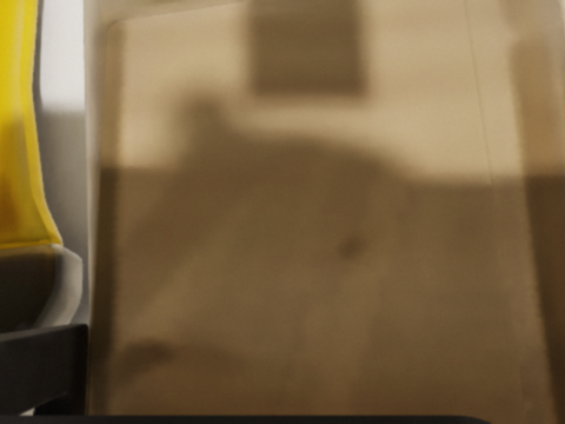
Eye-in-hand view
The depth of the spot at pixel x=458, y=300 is 11.7 centimeters.
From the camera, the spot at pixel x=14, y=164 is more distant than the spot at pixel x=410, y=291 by 6.2 centimeters.
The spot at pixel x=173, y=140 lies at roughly 12.9 centimeters from the camera.
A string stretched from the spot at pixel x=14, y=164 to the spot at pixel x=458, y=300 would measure 11.4 centimeters.
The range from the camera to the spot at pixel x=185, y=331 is 12.0 centimeters.
